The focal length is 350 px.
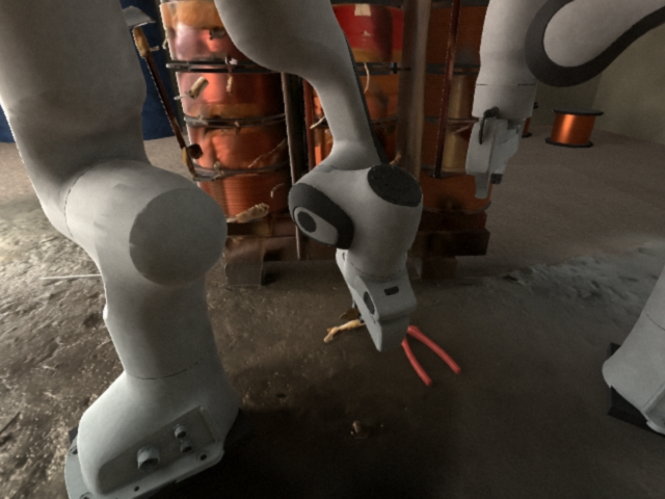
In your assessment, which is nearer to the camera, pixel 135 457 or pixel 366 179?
pixel 366 179

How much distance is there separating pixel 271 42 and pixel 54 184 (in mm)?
248

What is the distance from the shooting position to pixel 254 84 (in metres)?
0.714

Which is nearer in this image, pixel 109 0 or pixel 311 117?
pixel 109 0

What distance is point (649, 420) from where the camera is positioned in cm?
49.7

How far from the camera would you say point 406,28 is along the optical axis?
77.2 cm

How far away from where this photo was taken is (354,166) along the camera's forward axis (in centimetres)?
48.3

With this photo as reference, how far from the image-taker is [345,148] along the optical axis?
0.511 metres

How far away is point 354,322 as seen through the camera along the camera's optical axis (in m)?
0.741

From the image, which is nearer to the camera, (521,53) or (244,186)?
(521,53)

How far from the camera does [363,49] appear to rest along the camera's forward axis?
0.671 m

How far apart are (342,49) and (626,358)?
632mm

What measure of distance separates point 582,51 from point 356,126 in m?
0.269

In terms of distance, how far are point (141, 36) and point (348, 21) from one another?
358mm

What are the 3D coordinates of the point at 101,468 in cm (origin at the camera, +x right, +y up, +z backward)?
(-26.9, -25.5, -43.2)

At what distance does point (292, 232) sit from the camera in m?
0.855

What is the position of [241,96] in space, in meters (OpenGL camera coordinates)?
(-0.178, 0.305, -0.713)
